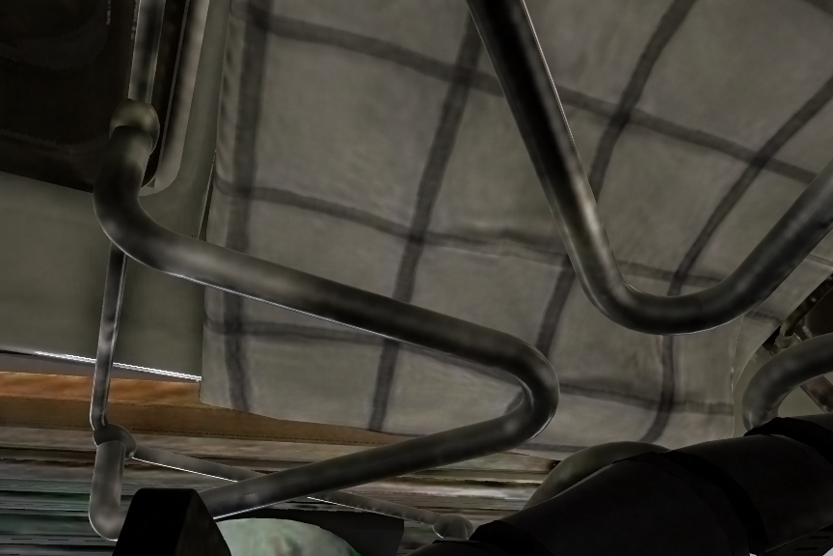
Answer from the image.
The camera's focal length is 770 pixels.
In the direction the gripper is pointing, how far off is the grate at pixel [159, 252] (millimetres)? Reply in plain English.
The remaining forward travel before the fingers are even with the grate at pixel [159, 252] is 28 millimetres.
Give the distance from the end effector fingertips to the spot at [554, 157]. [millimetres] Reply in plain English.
From the end effector fingertips to the spot at [554, 157] it is 41 millimetres.
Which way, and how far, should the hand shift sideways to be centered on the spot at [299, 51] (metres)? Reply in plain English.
The sideways correction needed to align the end effector with the spot at [299, 51] is 0.042 metres left.
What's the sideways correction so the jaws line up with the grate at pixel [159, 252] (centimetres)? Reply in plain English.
The lateral move that lines the hand up with the grate at pixel [159, 252] is 6.0 centimetres left.
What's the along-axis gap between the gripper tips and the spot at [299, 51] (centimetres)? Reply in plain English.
The forward distance from the fingertips along the gripper's axis to the spot at [299, 51] is 6.9 centimetres.
